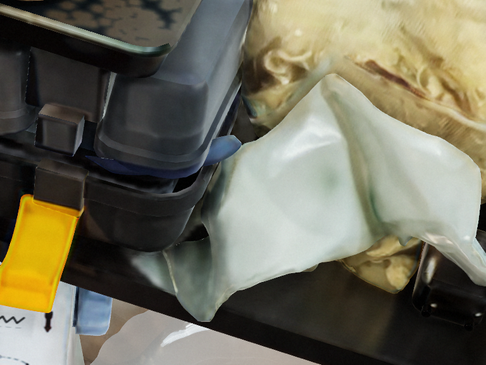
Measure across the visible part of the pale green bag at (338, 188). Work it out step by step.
Actual size ≈ 12.8 cm
Opposite edges: (201, 206), (480, 170)
Size in the image = √((480 − 201)² + (206 − 170)²) = 281 px
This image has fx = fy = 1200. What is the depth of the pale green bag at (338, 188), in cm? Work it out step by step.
Depth = focal length × actual size / size in the image = 1200 × 12.8 / 281 = 54.7 cm
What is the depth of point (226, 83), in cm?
53.4
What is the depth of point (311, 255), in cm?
52.2
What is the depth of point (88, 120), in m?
0.505
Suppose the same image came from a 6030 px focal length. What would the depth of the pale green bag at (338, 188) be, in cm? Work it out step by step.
Depth = focal length × actual size / size in the image = 6030 × 12.8 / 281 = 274.7 cm
